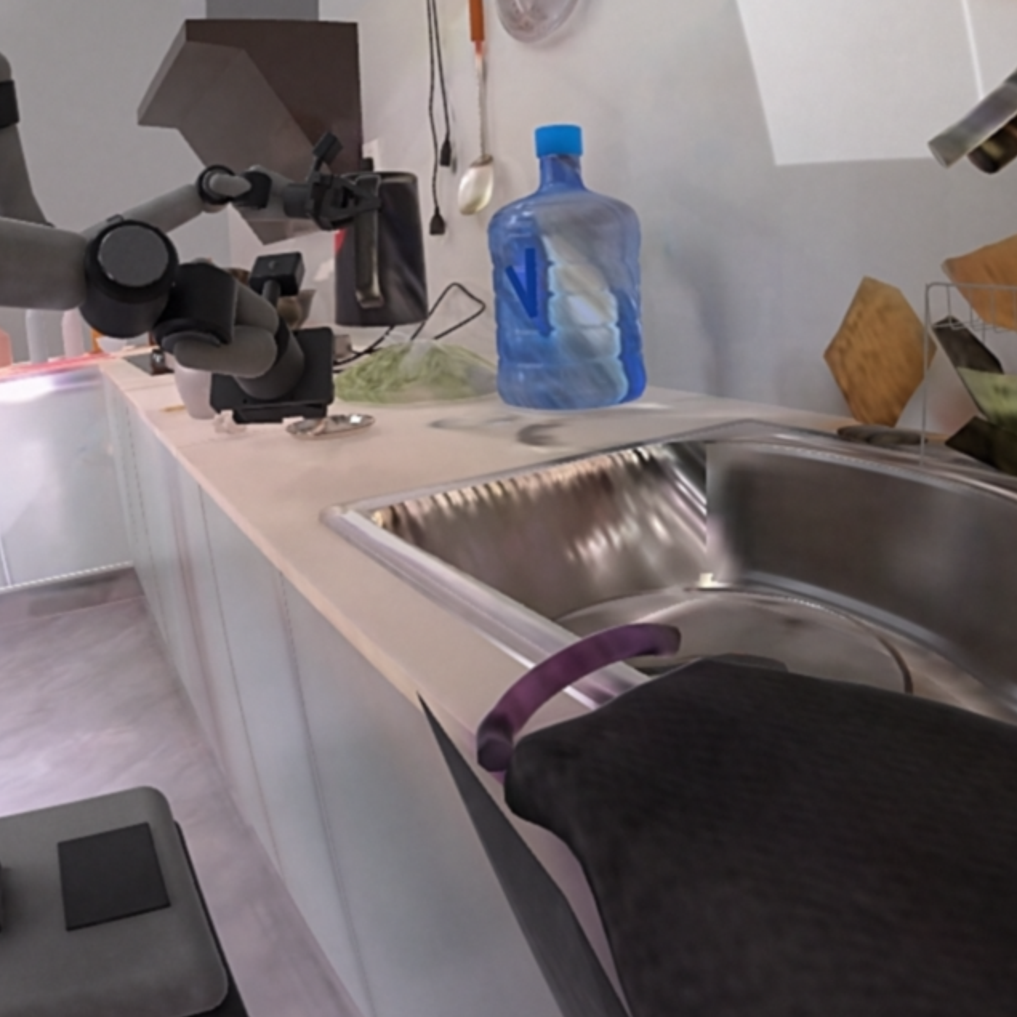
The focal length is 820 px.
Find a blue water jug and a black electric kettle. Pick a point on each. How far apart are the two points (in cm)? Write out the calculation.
Blue water jug: pixel (590, 327), depth ≈ 89.9 cm
Black electric kettle: pixel (386, 287), depth ≈ 123.1 cm
Gap across the image ≈ 30.2 cm
Depth gap = 123.1 - 89.9 = 33.2 cm
Distance = sqrt(gap across the image^2 + depth gap^2) = sqrt(30.2^2 + 33.2^2) = 44.9 cm
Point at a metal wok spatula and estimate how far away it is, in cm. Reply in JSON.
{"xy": [473, 196], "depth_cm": 131.7}
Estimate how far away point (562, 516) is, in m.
0.683
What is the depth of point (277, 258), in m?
0.664
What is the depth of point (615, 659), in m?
0.306
